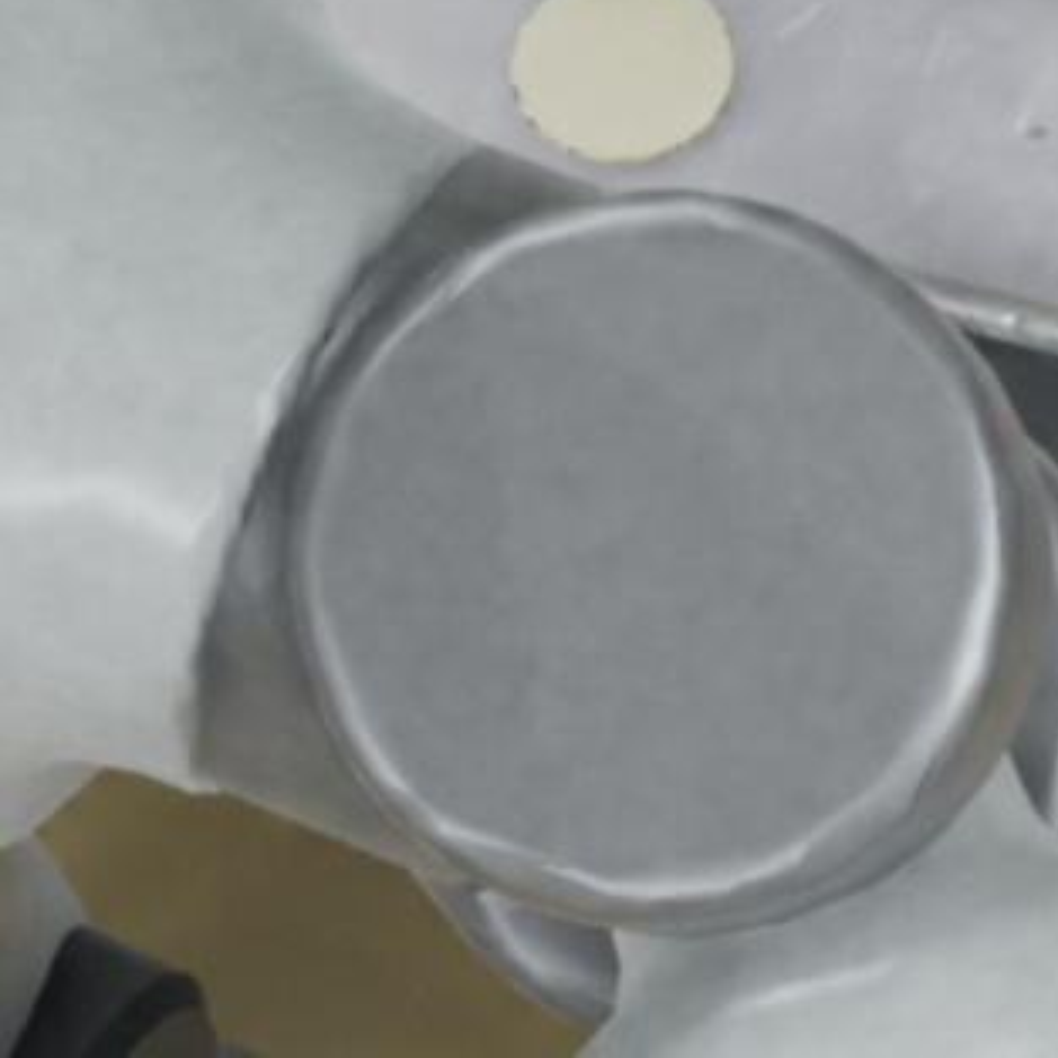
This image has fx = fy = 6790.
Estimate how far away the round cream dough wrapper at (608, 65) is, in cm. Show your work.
Physical span ≈ 4.5 cm
Endpoints: (511, 65), (736, 65)
Span in pixels = 736 − 511 = 225 px
Distance from the camera = focal length × physical span / span in pixels = 6790 × 4.5 / 225 = 135.8 cm
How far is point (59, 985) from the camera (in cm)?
128.3
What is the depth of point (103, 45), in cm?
91.7
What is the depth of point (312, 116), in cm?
92.5
